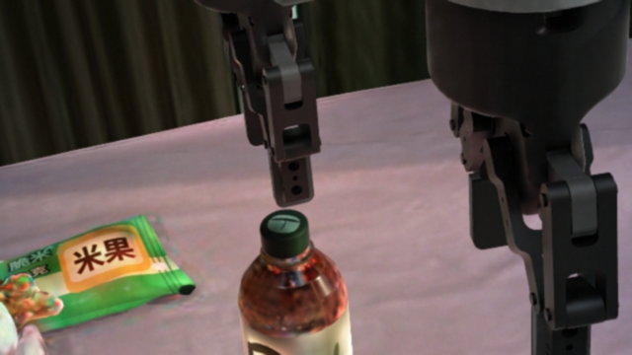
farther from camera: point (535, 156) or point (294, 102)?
point (294, 102)
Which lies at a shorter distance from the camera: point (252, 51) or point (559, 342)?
point (559, 342)
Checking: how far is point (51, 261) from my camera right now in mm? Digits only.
1139
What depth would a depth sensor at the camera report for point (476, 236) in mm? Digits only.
664
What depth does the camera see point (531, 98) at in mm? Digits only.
534
